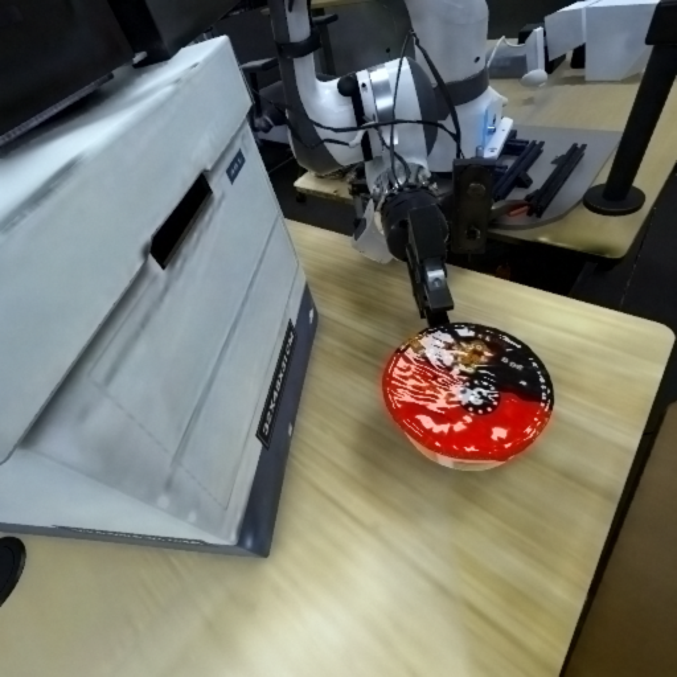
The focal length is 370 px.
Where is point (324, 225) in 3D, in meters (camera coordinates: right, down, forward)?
(-0.079, -0.644, 2.117)

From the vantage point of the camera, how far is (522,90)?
0.93 metres

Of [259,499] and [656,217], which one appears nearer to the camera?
[259,499]

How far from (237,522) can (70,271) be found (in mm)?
221

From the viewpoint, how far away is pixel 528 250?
1.33 metres

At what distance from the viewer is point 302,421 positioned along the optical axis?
425 mm

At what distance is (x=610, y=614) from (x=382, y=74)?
0.57 m

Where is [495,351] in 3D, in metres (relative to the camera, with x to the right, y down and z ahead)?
(0.144, 0.012, 0.341)

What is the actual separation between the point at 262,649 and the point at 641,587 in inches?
12.55

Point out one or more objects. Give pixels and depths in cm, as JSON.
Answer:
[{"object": "instant noodle bowl", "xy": [483, 382], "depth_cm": 32.4}]

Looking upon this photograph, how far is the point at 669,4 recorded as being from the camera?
1.355ft

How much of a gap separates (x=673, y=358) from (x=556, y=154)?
36.45 inches

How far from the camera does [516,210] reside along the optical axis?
2.008 feet

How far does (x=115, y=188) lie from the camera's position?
18.0 cm

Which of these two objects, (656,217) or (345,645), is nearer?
(345,645)

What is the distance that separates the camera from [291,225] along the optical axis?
0.70 metres

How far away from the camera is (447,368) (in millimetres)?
341

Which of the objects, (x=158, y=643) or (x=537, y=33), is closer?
(x=158, y=643)
